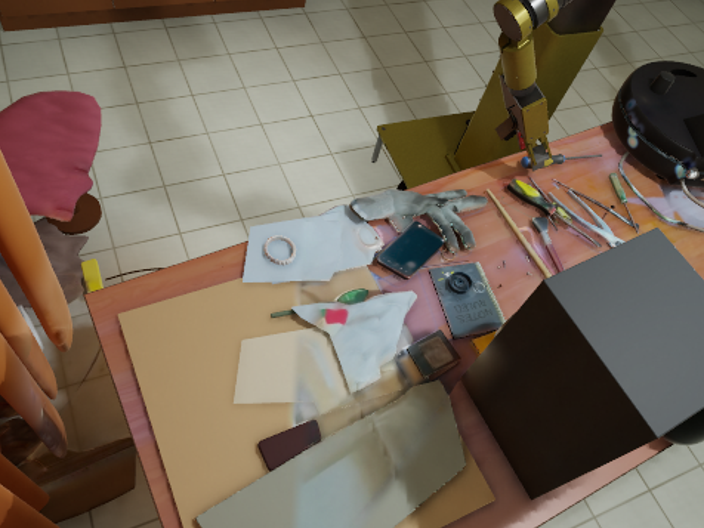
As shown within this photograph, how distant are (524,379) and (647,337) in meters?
0.157

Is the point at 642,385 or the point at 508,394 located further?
the point at 508,394

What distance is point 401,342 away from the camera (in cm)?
89.2

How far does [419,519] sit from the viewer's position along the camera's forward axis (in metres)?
0.752

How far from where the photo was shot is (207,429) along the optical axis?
767 millimetres

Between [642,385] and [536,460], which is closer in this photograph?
[642,385]

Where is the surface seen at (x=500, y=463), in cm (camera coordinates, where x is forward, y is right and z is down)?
(82.1, 21.0, 28.2)

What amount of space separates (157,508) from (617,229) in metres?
0.924

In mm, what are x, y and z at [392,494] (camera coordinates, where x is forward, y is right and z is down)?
(755, 53, 302)

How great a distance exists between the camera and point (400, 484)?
0.764m

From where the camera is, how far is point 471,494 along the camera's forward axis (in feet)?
2.569

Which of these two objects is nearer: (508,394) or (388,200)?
(508,394)

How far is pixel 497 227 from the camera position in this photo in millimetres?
1069

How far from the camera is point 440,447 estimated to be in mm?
803

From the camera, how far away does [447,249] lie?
1.015m

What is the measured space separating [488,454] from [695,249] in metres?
0.625

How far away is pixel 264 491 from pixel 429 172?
1.218 metres
